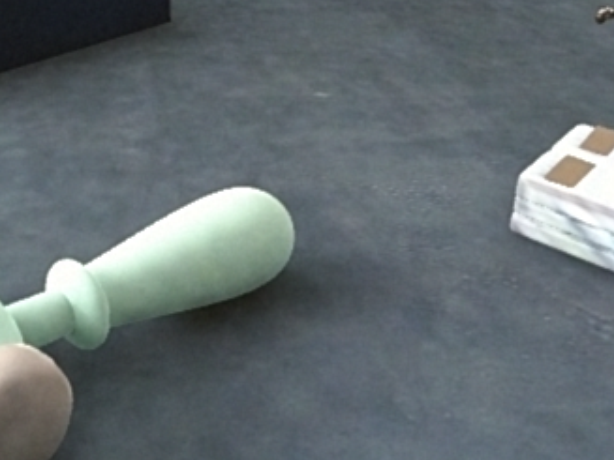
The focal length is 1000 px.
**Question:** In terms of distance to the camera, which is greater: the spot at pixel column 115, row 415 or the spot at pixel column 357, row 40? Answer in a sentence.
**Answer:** The spot at pixel column 357, row 40 is deeper.

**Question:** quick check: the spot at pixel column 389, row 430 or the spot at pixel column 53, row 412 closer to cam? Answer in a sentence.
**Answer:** The closer one is the spot at pixel column 53, row 412.

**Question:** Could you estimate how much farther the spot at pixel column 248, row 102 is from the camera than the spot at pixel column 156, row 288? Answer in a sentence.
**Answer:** That's about 6.5 inches.

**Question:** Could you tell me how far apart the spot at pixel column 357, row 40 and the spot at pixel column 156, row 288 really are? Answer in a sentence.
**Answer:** I get 10.9 inches.

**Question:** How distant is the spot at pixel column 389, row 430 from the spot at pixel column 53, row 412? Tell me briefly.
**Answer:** Approximately 3.4 inches.

